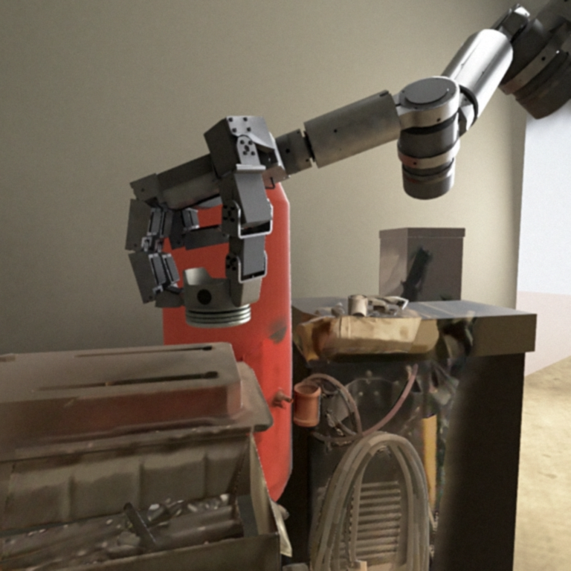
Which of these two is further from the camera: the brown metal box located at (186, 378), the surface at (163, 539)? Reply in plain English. Out of the brown metal box located at (186, 378) and the surface at (163, 539), the one further from the camera is the brown metal box located at (186, 378).
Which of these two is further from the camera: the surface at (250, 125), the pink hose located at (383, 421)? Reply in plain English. Out of the surface at (250, 125) and the pink hose located at (383, 421), the one further from the camera is the pink hose located at (383, 421).
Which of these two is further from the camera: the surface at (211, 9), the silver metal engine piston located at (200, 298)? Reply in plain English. Out of the surface at (211, 9) and the silver metal engine piston located at (200, 298), the one further from the camera is the surface at (211, 9).
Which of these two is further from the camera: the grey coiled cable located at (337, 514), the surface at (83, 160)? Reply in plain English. Out of the grey coiled cable located at (337, 514) and the surface at (83, 160), the one further from the camera is the surface at (83, 160).
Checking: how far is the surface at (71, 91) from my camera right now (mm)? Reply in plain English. The photo places the surface at (71, 91) at a depth of 1281 millimeters.
